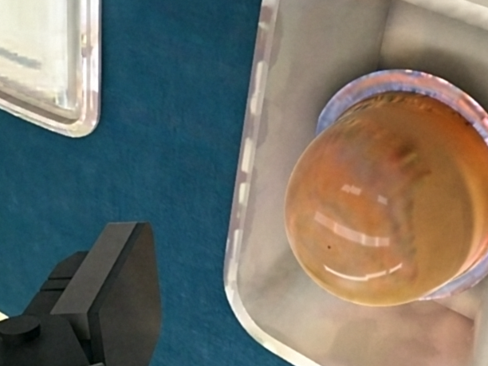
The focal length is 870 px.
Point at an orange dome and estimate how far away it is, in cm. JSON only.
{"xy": [422, 198], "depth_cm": 28.2}
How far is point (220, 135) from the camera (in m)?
0.41
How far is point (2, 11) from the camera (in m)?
0.45
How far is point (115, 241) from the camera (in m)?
0.14
